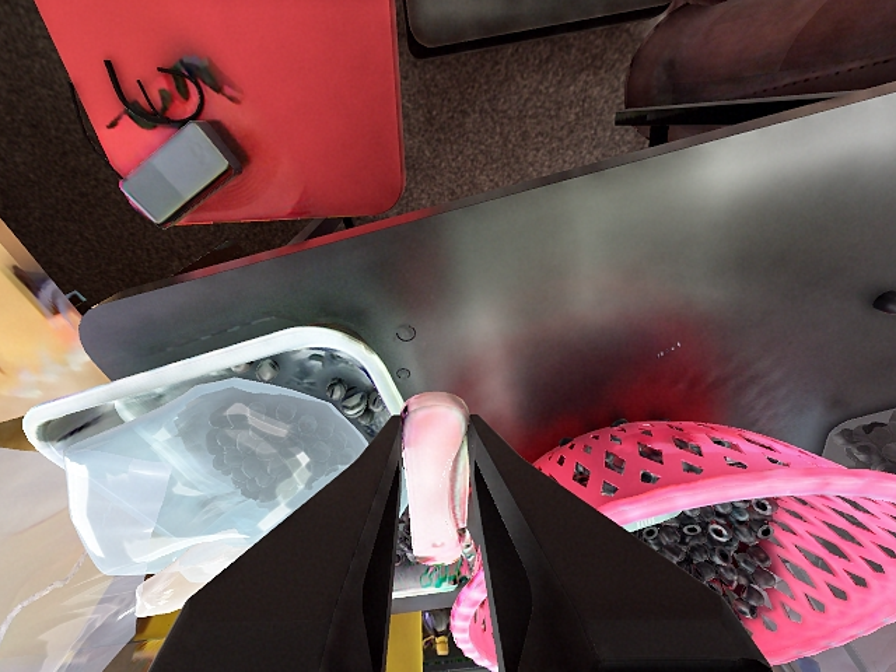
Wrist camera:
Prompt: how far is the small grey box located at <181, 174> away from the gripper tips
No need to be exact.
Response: 44 centimeters

